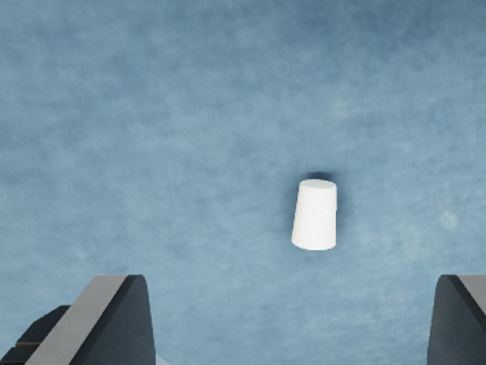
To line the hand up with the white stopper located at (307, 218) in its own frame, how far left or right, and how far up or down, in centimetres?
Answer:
Shift 0.9 cm right and 2.9 cm down.
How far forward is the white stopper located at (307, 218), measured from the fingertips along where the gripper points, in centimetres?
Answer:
That'd be 13.7 cm.
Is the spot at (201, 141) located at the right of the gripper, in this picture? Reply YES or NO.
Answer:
NO.
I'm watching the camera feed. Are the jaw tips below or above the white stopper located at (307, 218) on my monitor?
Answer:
In the picture, the jaw tips are below the white stopper located at (307, 218).
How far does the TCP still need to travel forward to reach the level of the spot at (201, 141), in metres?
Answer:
Around 0.152 m forward.
